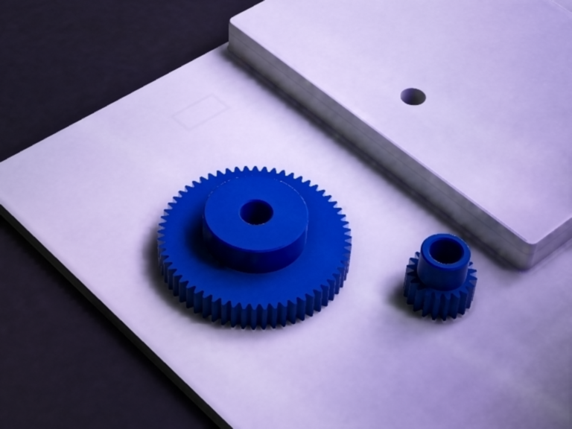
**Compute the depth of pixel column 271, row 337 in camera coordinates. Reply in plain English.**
The camera is separated from pixel column 271, row 337 by 41.9 cm.

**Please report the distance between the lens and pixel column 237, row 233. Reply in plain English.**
Relative to the camera, pixel column 237, row 233 sits at a depth of 42.1 cm.

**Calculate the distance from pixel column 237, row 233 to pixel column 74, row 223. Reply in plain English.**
Between pixel column 237, row 233 and pixel column 74, row 223, the distance is 6.2 cm.

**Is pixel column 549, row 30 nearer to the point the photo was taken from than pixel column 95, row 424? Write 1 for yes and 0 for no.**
0

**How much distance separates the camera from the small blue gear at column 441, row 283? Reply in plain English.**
The small blue gear at column 441, row 283 sits 41.9 cm from the camera.

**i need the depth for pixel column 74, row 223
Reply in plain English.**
The distance from the camera to pixel column 74, row 223 comes out to 44.8 cm.

